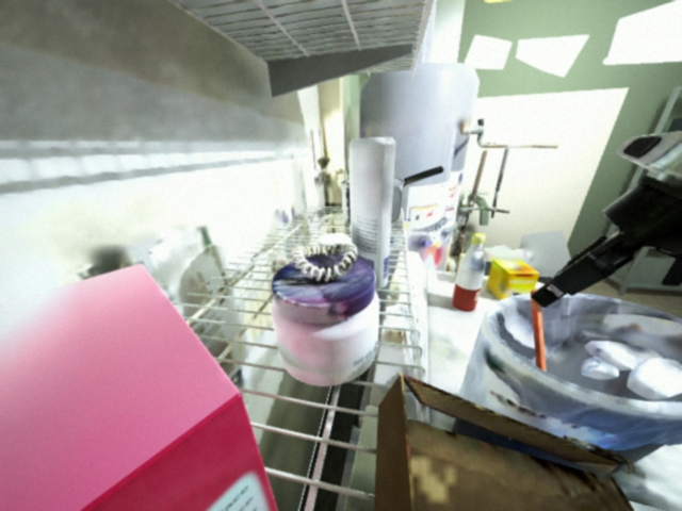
Q1. If I drew a straight line from the yellow package at (507, 279) to the large white bottle at (369, 193), how long would it be, in millimetres? Answer in JSON.
A1. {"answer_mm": 704}

Q2. If I'm looking through this camera, how far away is the yellow package at (507, 279), in millimetres? Answer in JSON.
A2. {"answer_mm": 764}

Q3. quick check: the coiled hair tie at (301, 256) or the orange stick at (535, 309) closer to cam? Answer in JSON.
A3. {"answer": "coiled hair tie"}

